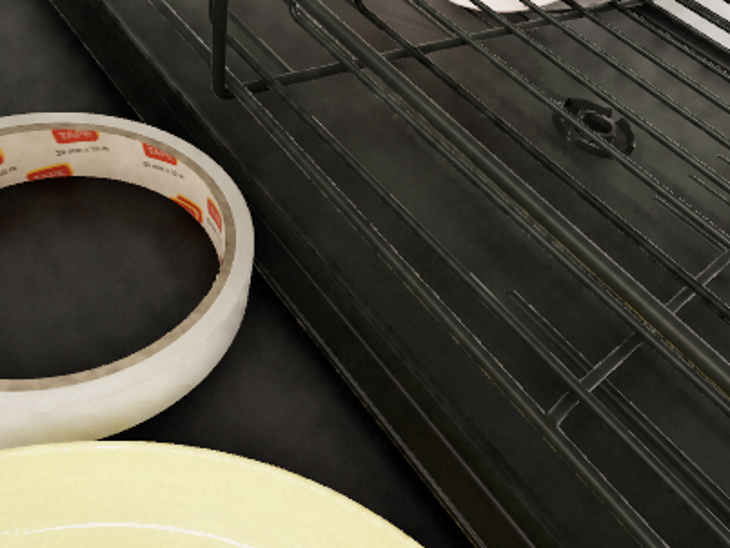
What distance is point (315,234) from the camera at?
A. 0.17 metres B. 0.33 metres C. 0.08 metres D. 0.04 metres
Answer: A
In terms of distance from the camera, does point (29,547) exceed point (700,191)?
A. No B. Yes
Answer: A
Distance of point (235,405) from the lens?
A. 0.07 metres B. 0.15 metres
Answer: B
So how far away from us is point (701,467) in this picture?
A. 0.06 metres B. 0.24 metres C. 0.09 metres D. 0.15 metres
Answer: D
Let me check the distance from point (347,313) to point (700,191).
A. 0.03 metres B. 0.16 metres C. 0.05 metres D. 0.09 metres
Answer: B
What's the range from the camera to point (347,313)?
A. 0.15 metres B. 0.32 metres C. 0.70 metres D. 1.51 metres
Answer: A
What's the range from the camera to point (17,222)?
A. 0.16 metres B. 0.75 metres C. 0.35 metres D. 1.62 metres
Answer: A
